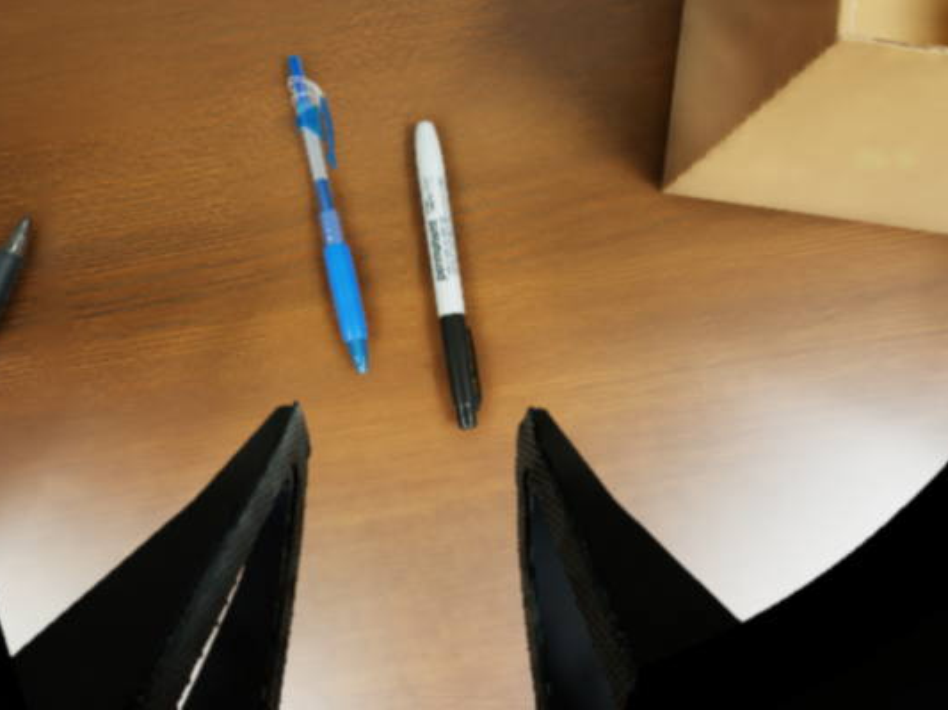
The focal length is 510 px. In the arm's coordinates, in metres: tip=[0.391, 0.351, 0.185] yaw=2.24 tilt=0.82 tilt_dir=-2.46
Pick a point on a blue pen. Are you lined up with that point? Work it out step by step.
Blue pen: at (353, 330)
Where the gripper would land if lowered vertically: (424, 404)
Gap right in the picture ≈ -0.030 m
Gap up in the picture ≈ 0.031 m
Picture right, in the arm's axes = (cos(yaw), sin(yaw)) = (cos(2.24), sin(2.24)) = (-0.620, 0.784)
Picture up, in the arm's axes = (-sin(yaw), cos(yaw)) = (-0.784, -0.620)
Move = gap right × picture right + gap up × picture up = -0.030 × (-0.620, 0.784) + 0.031 × (-0.784, -0.620) = (-0.006, -0.043) m
Target = tip + move = (0.391, 0.351) + (-0.006, -0.043) = (0.385, 0.308) m
Distance to move = √((-0.006)² + (-0.043)²) = 0.043 m
Lined up (within 0.02 m)? 0.043 ≥ 0.02, so no
